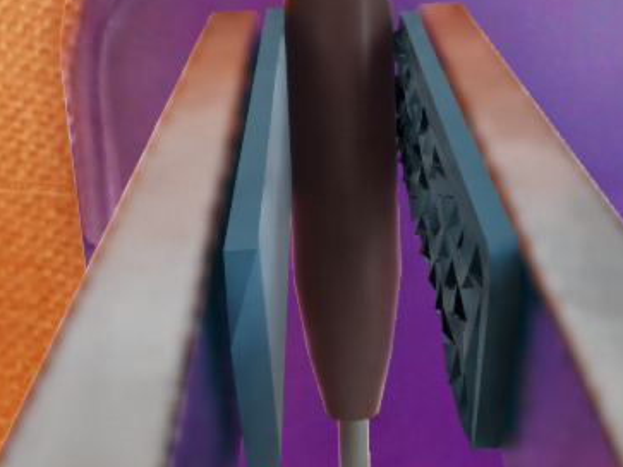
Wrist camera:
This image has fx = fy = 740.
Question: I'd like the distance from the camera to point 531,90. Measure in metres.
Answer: 0.131 metres

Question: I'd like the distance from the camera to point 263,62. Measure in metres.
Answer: 0.072 metres

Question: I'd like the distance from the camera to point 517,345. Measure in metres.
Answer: 0.047 metres

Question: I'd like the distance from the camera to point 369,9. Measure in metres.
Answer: 0.085 metres

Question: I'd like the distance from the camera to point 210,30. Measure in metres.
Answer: 0.083 metres

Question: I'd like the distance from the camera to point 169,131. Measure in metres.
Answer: 0.060 metres

